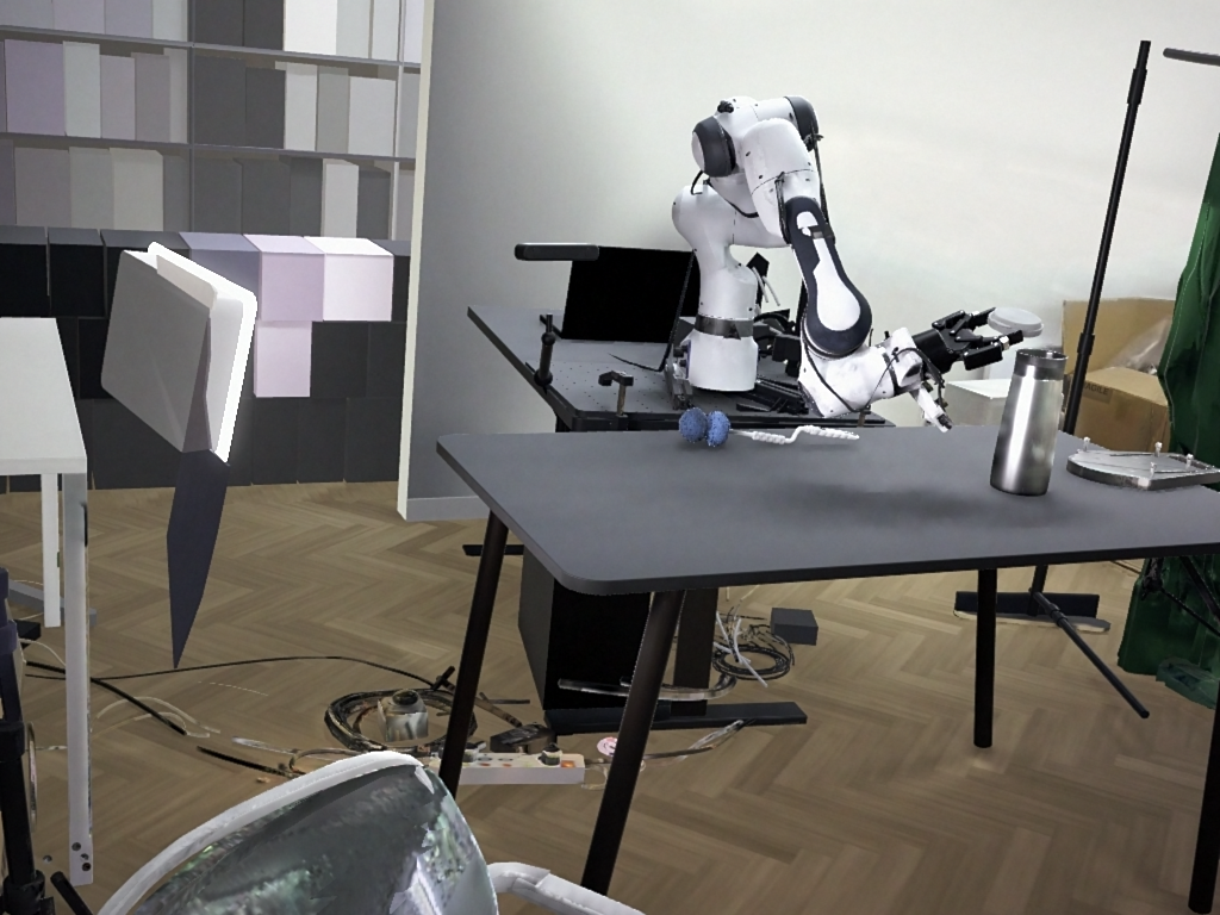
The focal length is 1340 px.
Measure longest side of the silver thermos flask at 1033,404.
24 cm
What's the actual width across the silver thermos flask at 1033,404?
9 cm
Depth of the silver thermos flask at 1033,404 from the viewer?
215 cm
